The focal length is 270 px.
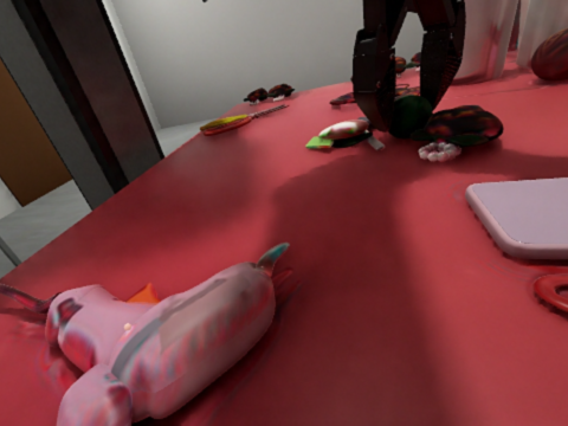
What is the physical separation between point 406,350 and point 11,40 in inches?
20.68

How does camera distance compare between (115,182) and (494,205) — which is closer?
(494,205)

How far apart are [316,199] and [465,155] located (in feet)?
0.450

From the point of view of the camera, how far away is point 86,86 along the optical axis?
35.8 cm

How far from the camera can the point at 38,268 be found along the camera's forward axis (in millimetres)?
215

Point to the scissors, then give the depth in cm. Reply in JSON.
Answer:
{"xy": [207, 128], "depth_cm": 54.6}

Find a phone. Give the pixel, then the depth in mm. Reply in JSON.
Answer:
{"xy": [556, 207], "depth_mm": 170}

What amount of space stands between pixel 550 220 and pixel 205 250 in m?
0.202

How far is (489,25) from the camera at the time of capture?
16.44 inches

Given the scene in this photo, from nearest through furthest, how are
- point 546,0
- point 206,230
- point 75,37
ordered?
1. point 206,230
2. point 75,37
3. point 546,0

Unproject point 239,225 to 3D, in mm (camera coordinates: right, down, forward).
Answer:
(-39, 11, 224)

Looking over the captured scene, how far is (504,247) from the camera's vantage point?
157 millimetres

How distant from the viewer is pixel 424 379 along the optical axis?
11.1 cm

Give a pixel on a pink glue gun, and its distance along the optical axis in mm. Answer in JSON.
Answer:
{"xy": [127, 346], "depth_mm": 109}

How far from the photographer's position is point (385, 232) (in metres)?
0.189

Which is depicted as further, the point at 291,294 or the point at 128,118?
the point at 128,118

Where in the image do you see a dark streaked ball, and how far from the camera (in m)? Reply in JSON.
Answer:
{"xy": [560, 60], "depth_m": 0.372}

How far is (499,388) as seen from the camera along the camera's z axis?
107 millimetres

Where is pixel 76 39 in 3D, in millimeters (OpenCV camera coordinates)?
(-294, -244, 345)

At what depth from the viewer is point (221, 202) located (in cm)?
26.4

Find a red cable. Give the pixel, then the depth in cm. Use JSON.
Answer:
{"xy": [37, 304], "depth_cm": 15.4}

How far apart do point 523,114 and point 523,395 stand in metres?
0.318
